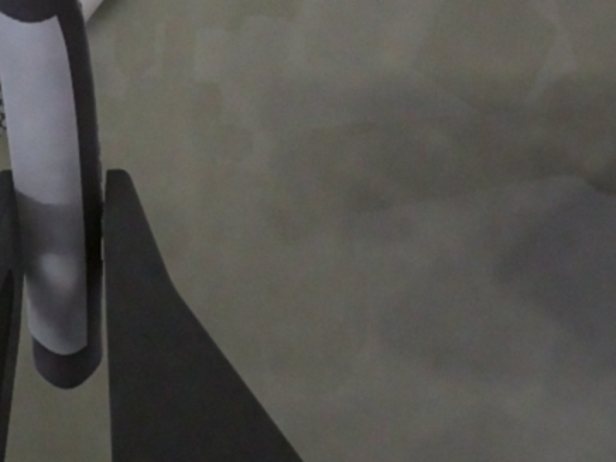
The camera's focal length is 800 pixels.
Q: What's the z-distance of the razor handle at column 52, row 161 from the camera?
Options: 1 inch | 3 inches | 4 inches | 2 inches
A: 4 inches
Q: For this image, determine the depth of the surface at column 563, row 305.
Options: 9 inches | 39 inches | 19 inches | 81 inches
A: 9 inches
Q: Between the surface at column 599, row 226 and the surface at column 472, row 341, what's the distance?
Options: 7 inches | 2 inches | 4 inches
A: 2 inches
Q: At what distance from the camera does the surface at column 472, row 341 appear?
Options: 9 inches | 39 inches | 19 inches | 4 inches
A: 9 inches
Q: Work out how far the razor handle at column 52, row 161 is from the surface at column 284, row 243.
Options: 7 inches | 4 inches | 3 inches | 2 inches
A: 4 inches
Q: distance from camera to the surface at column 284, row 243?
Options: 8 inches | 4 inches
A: 8 inches
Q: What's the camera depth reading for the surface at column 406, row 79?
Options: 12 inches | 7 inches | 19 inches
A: 7 inches
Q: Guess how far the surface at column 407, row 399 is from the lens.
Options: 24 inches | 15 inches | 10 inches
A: 10 inches
